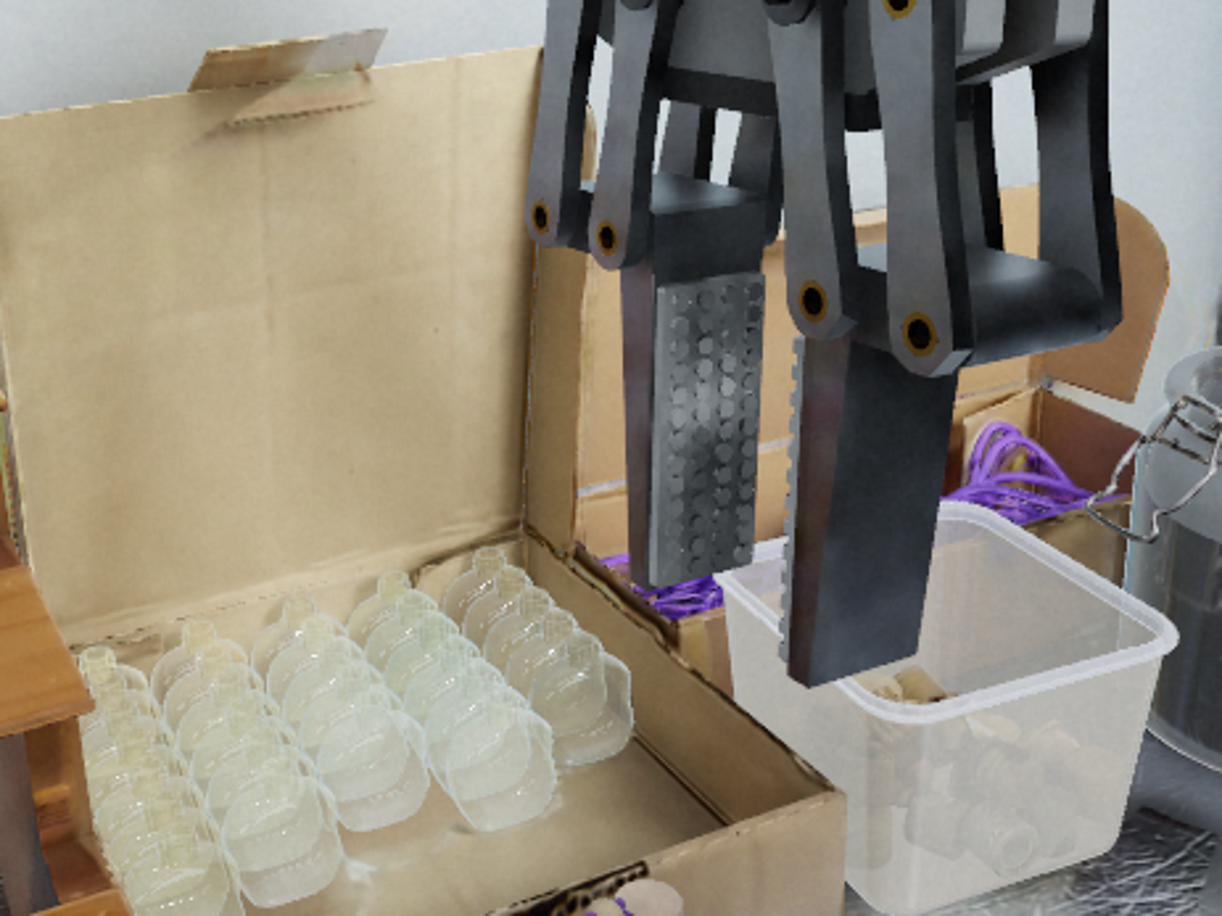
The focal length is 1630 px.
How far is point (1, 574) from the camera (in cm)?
43.5
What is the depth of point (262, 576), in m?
0.629
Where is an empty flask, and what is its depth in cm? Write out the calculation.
Location: (494, 748)
Endpoints: (459, 807), (546, 720)
Size in pixels = sqrt((546 - 459)**2 + (807 - 720)**2) = 123 px
True size ~ 4.2 cm
Distance = focal length * true size / size in pixels = 1630 * 4.2 / 123 = 55.7 cm
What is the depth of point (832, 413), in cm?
23.6
